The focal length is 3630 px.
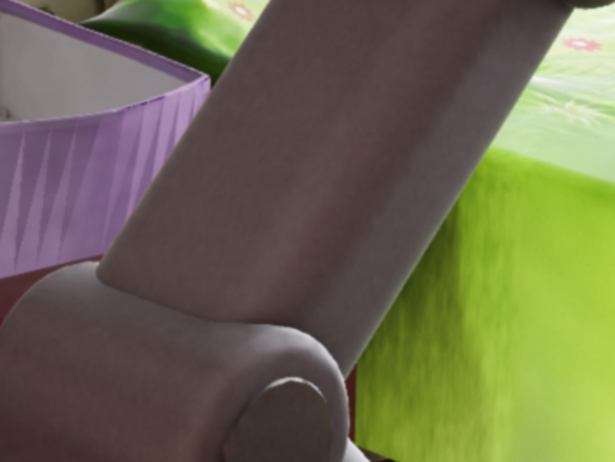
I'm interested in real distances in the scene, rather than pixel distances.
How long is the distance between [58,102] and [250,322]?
948 millimetres

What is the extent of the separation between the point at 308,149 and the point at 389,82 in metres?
0.067

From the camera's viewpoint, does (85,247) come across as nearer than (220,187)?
No

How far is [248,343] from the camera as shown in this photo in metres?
2.210

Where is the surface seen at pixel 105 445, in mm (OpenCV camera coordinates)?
(-124, 131, 2227)

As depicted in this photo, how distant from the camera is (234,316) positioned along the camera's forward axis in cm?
223.6

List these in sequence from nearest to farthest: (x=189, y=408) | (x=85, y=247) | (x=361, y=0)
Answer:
(x=189, y=408) < (x=361, y=0) < (x=85, y=247)

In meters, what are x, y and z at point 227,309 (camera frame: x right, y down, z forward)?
(-0.049, 0.048, 2.239)

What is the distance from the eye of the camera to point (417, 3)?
230.6cm

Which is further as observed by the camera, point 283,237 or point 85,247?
point 85,247

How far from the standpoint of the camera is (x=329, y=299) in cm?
225.9

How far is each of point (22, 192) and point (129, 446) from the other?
2.354ft

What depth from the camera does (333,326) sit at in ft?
7.443

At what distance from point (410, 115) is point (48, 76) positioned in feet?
3.019

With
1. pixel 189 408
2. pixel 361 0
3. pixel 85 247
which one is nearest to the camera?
pixel 189 408

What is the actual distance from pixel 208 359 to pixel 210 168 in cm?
15.8

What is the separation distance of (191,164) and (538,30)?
0.792 feet

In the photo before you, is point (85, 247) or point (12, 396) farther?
point (85, 247)

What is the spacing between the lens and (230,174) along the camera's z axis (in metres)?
2.298

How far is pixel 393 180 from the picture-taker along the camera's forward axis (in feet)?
7.478

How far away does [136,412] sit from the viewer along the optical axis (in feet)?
7.253

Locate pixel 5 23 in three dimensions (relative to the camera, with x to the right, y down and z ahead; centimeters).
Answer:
(-26.4, -18.1, 318.5)

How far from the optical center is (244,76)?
2.341 metres
